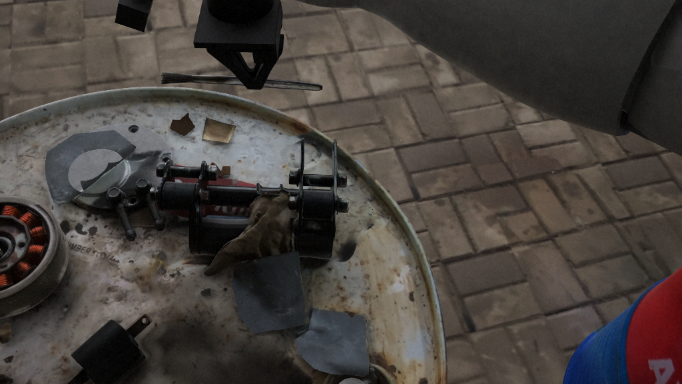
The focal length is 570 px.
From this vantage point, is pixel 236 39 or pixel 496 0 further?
pixel 236 39

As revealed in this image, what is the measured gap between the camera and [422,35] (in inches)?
10.89

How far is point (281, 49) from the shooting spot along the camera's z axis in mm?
501

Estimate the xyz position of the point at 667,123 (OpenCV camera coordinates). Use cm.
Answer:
(12.2, -2.6, 21.4)

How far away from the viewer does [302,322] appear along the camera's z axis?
557 mm

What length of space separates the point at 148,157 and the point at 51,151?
105 mm

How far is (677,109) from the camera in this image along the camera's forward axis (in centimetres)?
20.7

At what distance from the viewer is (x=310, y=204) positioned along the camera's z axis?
0.56 metres

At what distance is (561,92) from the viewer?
0.23 m

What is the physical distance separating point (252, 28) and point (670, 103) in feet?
1.12

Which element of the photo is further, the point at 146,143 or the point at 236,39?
the point at 146,143

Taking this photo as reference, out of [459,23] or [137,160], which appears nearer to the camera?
[459,23]

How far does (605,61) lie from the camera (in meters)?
0.21

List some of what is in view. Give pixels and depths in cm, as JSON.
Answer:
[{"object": "black shock absorber assembly", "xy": [201, 236], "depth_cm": 56.5}, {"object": "grey sheet", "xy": [334, 337], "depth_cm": 55.3}, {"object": "dirty tan cloth", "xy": [259, 242], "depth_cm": 56.3}, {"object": "grey round engine cover", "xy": [137, 169], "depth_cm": 63.6}, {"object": "black cylindrical component", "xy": [103, 350], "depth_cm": 49.7}, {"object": "small paintbrush", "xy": [234, 81], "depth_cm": 56.6}]

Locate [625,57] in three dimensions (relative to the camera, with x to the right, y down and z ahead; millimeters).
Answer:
(104, -49, 208)

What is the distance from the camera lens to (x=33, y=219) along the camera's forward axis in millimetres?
554

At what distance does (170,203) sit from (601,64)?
0.43 meters

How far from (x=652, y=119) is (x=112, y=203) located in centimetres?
52.3
